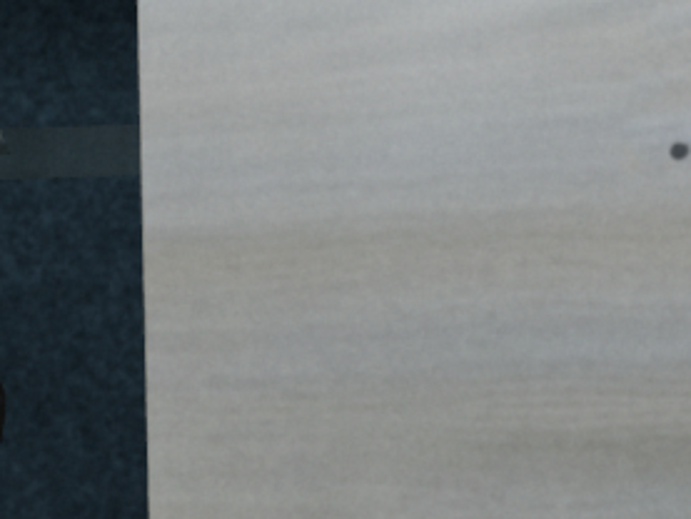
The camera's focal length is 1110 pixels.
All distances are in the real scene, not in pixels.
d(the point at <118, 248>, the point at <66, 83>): 14 centimetres
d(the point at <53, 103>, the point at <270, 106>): 73 centimetres
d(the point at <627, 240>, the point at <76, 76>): 76 centimetres
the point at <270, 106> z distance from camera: 20 centimetres
